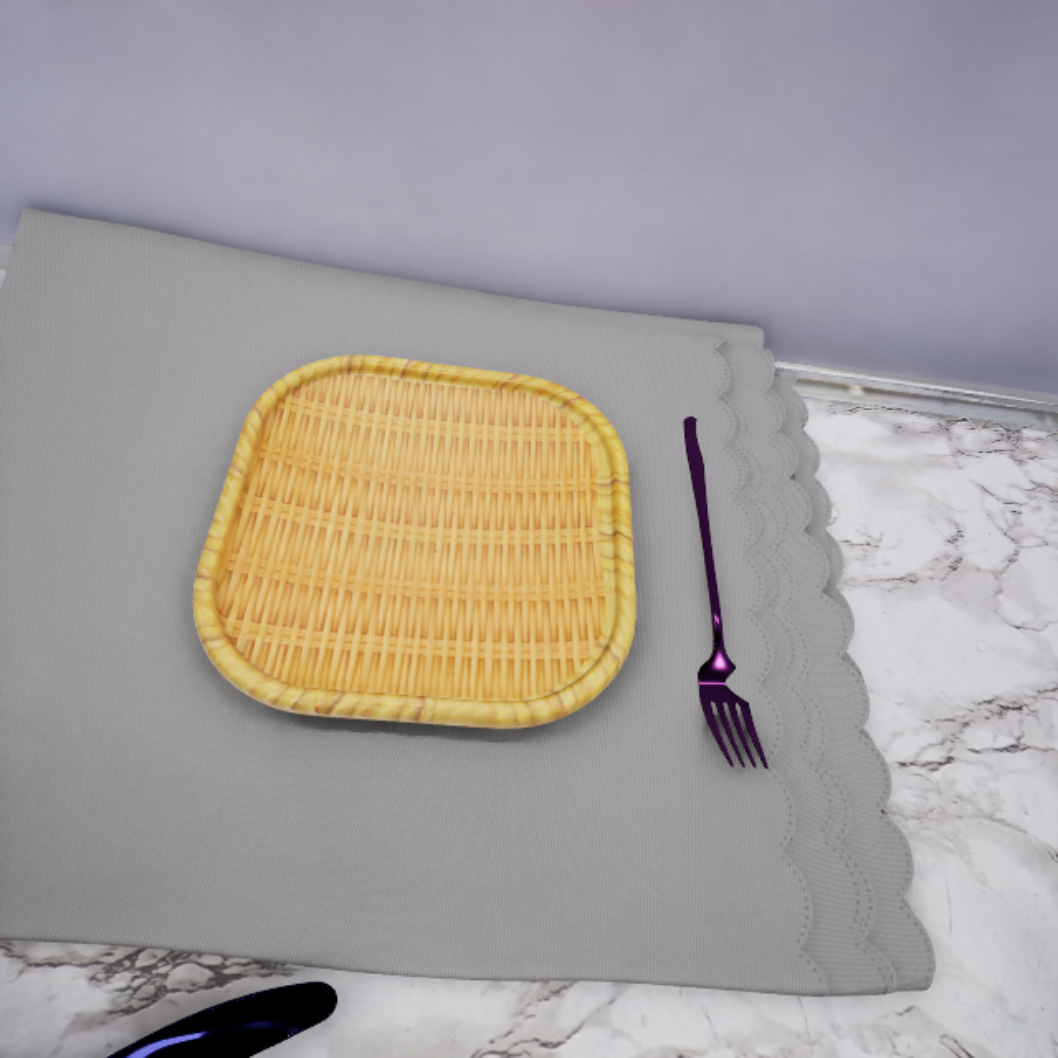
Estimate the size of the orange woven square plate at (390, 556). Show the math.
Physical span ≈ 19.8 cm
Edge pixels: (210, 526), (632, 555)
Span in the image = √((632 - 210)² + (555 - 526)²) = 423 px
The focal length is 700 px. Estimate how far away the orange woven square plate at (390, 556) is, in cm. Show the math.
Distance from the camera = focal length × physical span / span in the image = 700 × 19.8 / 423 = 32.8 cm
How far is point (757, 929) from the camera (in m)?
0.282
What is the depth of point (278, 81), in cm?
34.9
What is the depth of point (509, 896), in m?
0.278
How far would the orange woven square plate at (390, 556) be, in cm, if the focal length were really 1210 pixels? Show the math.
Distance from the camera = focal length × physical span / span in the image = 1210 × 19.8 / 423 = 56.6 cm
